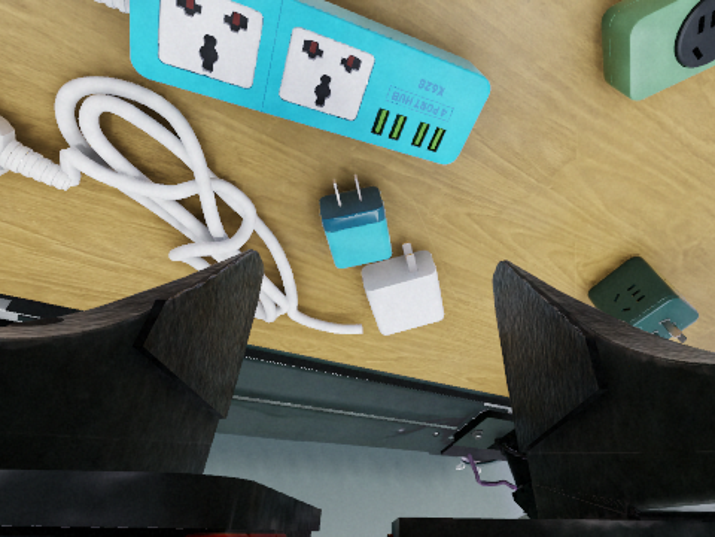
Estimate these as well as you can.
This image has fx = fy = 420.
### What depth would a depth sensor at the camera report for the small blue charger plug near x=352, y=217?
24.7 centimetres.

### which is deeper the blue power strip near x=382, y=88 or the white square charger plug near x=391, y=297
The white square charger plug.

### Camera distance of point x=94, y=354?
7.5 centimetres.

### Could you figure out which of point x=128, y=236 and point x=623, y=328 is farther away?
Point x=128, y=236.

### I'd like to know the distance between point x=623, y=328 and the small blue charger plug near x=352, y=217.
18.1 centimetres.

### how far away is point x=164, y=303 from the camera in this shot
9.1 centimetres.

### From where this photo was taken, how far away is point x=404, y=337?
37.8 centimetres.

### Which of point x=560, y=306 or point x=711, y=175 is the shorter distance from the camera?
Point x=560, y=306.

